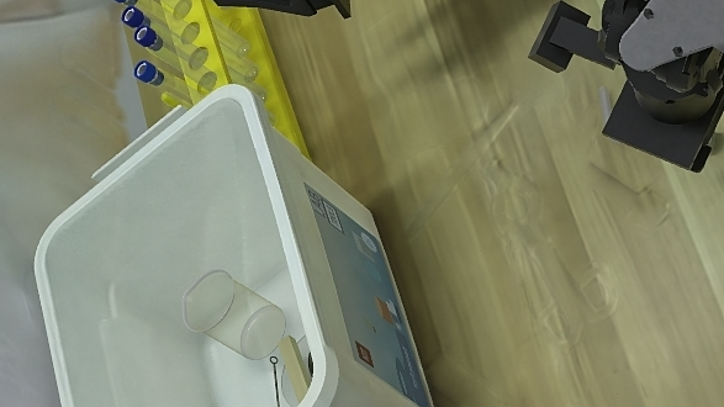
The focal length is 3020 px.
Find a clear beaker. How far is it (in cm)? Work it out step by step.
Location: (206, 310)
Edges: (189, 286), (276, 348)
Size in the image = √((276 - 189)² + (348 - 286)²) = 107 px
True size ≈ 8.4 cm
Depth = focal length · true size / size in the image = 3020 · 8.4 / 107 = 237.1 cm
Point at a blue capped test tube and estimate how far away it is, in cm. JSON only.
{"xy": [199, 72], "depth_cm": 244.7}
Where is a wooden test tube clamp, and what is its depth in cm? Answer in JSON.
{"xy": [286, 345], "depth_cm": 234.1}
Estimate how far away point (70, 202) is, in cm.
261.3
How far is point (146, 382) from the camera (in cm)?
234.6
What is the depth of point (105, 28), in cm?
278.3
